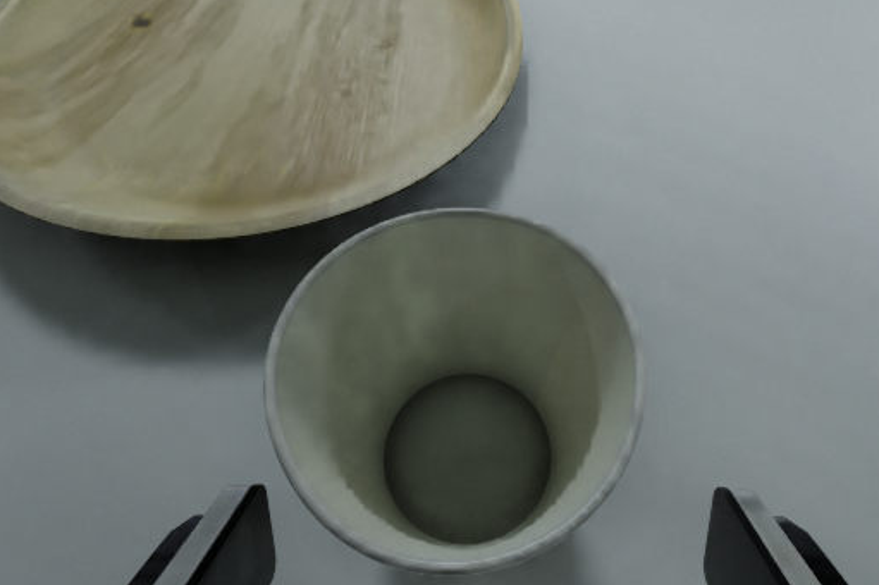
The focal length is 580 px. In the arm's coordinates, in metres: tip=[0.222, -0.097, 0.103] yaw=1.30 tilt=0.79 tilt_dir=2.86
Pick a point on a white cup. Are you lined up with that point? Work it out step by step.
White cup: pixel (444, 324)
Spot straight below the gripper: (486, 522)
Gap right in the picture ~ -0.013 m
Gap up in the picture ~ 0.051 m
Picture right, in the arm's axes = (cos(yaw), sin(yaw)) = (cos(1.30), sin(1.30)) = (0.267, 0.964)
Picture up, in the arm's axes = (-sin(yaw), cos(yaw)) = (-0.964, 0.267)
Move = gap right * picture right + gap up * picture up = -0.013 * (0.267, 0.964) + 0.051 * (-0.964, 0.267) = (-0.053, 0.001) m
Goal = tip + move = (0.222, -0.097) + (-0.053, 0.001) = (0.169, -0.096) m
Length of the move = sqrt((-0.053)**2 + 0.001**2) = 0.053 m
Lined up (within 0.02 m)? 0.053 >= 0.02, so no
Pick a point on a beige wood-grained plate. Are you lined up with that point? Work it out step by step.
Beige wood-grained plate: pixel (160, 23)
Spot straight below the gripper: (486, 522)
Gap right in the picture ~ -0.172 m
Gap up in the picture ~ 0.242 m
Picture right, in the arm's axes = (cos(yaw), sin(yaw)) = (cos(1.30), sin(1.30)) = (0.267, 0.964)
Picture up, in the arm's axes = (-sin(yaw), cos(yaw)) = (-0.964, 0.267)
Move = gap right * picture right + gap up * picture up = -0.172 * (0.267, 0.964) + 0.242 * (-0.964, 0.267) = (-0.279, -0.101) m
Goal = tip + move = (0.222, -0.097) + (-0.279, -0.101) = (-0.057, -0.198) m
Length of the move = sqrt((-0.279)**2 + (-0.101)**2) = 0.297 m
Lined up (within 0.02 m)? 0.297 >= 0.02, so no
